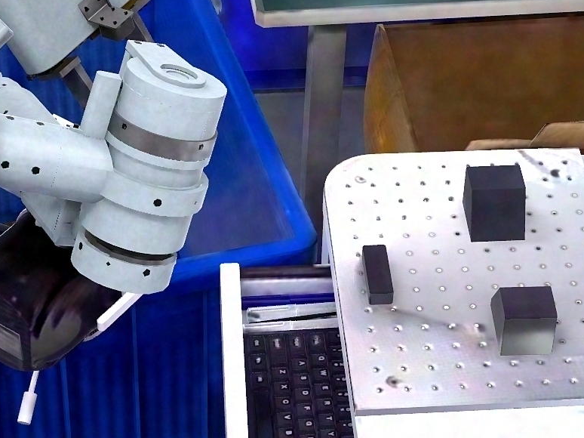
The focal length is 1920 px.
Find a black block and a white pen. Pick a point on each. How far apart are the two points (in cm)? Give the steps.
Black block: at (483, 200), depth: about 182.9 cm
White pen: at (263, 316), depth: about 185.0 cm
Offset across the image: about 23.7 cm
Depth offset = 185.0 - 182.9 = 2.1 cm
Total distance = sqrt(offset across the image^2 + depth offset^2) = sqrt(23.7^2 + 2.1^2) = 23.8 cm
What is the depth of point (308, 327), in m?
1.85
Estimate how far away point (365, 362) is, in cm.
171.1
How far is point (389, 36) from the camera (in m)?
2.29
